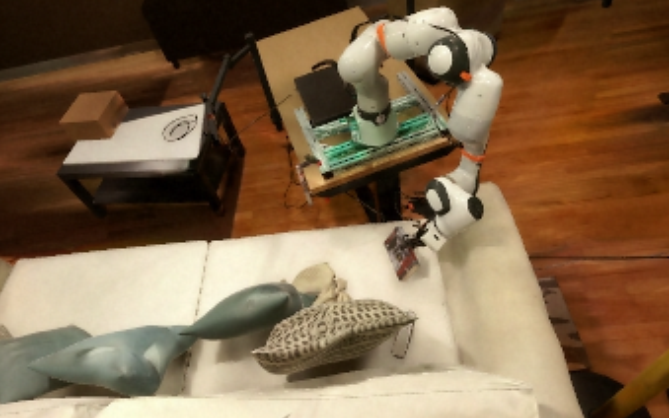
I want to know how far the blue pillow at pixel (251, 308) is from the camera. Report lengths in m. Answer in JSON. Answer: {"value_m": 1.22}
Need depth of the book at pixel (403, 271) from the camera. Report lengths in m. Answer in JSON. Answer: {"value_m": 1.51}
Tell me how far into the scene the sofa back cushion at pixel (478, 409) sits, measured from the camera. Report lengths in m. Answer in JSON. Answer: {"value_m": 0.89}
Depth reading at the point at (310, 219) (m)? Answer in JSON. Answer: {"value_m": 2.43}
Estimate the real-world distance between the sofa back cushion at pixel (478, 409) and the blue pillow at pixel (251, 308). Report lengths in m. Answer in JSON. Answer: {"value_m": 0.64}
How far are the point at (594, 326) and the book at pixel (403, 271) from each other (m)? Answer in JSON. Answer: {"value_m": 0.94}
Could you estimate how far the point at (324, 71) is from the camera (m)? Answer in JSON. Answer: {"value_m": 1.92}
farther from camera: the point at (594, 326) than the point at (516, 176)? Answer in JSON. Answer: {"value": false}
